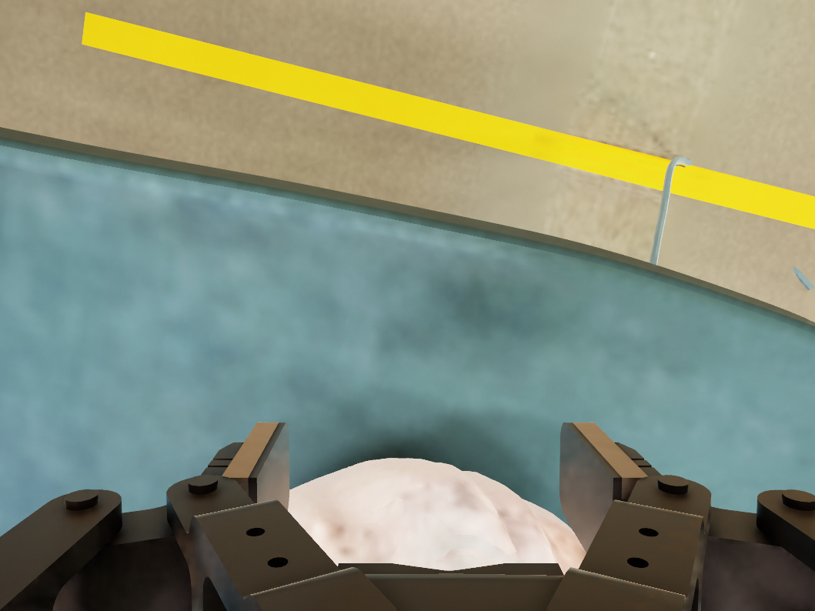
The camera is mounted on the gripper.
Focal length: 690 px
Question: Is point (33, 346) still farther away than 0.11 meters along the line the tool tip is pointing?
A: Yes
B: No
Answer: B

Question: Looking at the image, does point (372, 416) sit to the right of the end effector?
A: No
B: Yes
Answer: A

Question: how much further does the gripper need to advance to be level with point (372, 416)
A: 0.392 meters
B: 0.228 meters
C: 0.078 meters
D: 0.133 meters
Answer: C

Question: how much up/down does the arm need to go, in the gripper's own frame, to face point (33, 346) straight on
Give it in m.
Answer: 0.014 meters up

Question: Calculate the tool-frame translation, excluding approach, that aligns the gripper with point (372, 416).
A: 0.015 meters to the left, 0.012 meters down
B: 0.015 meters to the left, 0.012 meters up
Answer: A

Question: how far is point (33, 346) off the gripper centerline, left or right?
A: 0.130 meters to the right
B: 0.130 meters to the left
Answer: B

